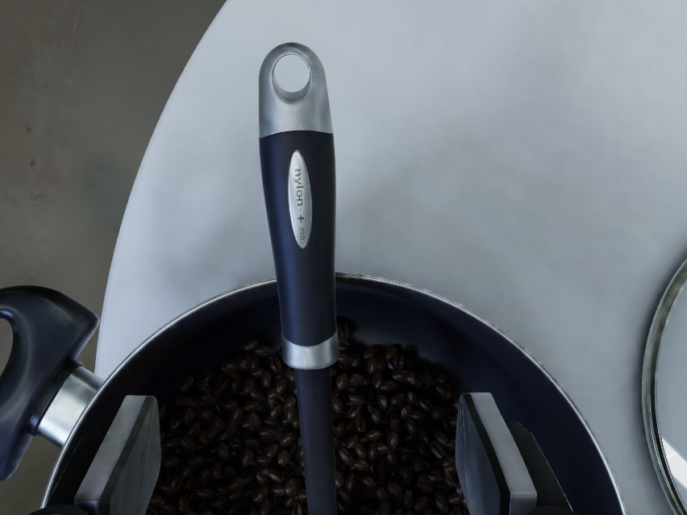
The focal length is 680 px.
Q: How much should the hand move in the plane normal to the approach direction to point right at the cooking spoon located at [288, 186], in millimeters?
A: Go 8 millimeters left and 27 millimeters up.
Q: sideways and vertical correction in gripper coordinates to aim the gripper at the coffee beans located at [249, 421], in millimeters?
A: Move the gripper 33 millimeters left and 125 millimeters down.
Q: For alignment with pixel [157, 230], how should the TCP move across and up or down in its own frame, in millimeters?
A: The in-plane displacement from the gripper axis to pixel [157, 230] amounts to 91 millimeters left and 36 millimeters down.
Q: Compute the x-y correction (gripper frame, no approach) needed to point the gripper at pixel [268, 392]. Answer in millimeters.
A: To line the gripper up with pixel [268, 392] in its own frame, it should move 23 millimeters left and 113 millimeters down.
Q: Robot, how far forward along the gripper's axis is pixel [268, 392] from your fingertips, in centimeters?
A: Estimated 19 centimeters.
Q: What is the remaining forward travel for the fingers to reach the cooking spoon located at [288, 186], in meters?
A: About 0.10 meters, forward only.
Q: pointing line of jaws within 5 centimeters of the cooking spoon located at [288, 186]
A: yes
